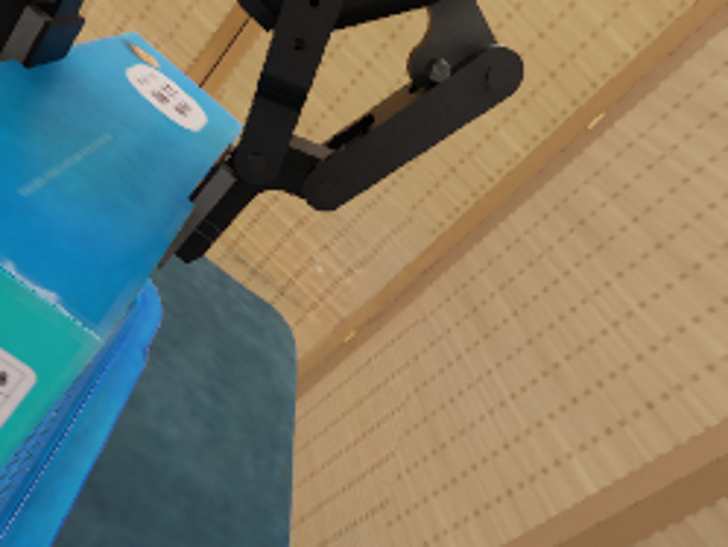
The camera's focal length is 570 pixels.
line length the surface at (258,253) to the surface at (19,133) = 983 mm
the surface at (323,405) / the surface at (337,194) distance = 987 mm
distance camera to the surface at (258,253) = 1084 mm
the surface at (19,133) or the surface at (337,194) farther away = the surface at (337,194)
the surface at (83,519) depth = 293 mm
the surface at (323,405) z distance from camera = 1094 mm
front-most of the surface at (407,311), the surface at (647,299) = the surface at (647,299)
